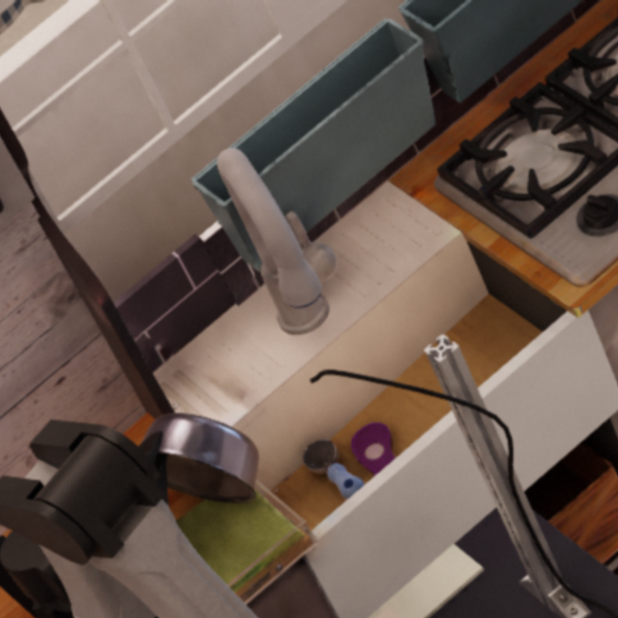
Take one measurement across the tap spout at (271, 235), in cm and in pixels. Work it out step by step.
Real size ≈ 15.6 cm
Edge pixels: (224, 150), (309, 305)
Size in the image = sqrt((309 - 224)^2 + (305 - 150)^2) = 177 px
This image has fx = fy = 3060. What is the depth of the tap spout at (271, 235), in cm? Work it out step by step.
Depth = focal length * real size / size in the image = 3060 * 15.6 / 177 = 269.7 cm
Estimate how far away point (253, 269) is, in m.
2.92
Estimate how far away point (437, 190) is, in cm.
292.6
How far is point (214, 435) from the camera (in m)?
2.69
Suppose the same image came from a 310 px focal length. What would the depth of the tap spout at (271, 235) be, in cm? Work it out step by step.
Depth = focal length * real size / size in the image = 310 * 15.6 / 177 = 27.3 cm
